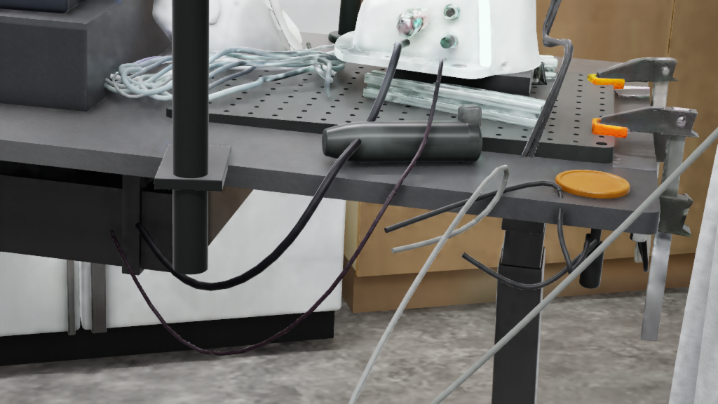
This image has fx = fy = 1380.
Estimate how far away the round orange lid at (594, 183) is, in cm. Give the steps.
Actual size ≈ 6.8 cm
Edges: (555, 180), (629, 187)
Size in pixels = √((629 - 555)² + (187 - 180)²) = 74 px
Distance = focal length · actual size / size in pixels = 1380 · 6.8 / 74 = 126.8 cm
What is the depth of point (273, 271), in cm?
278.0
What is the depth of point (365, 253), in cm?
297.3
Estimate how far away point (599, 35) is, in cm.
294.7
